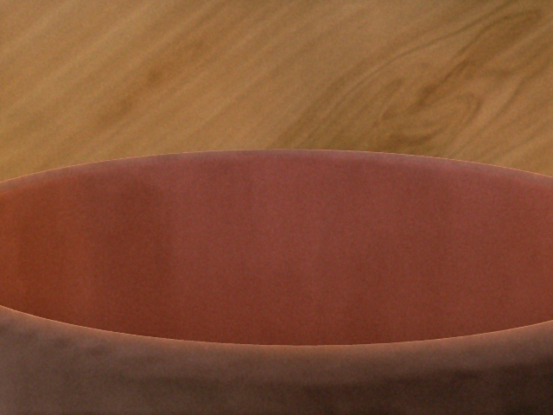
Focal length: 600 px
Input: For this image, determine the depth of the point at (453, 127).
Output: around 0.227 meters
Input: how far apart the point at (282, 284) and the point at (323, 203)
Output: around 0.017 meters
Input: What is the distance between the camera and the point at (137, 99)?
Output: around 0.249 meters
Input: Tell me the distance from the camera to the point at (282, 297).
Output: around 0.110 meters
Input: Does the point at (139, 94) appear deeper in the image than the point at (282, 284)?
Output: yes
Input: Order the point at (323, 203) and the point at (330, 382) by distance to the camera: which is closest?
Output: the point at (330, 382)
